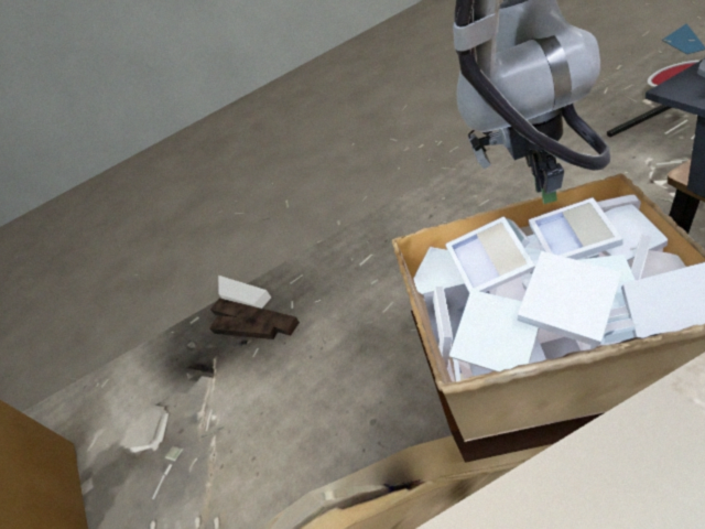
Between pixel x=20, y=516 and pixel x=252, y=293, the nearer to the camera turns out to be pixel x=20, y=516.
The dark battens @ x=266, y=322 appears at a camera distance of 191 centimeters.
From the viewpoint of this photo, pixel x=447, y=349 is 81 centimeters away.
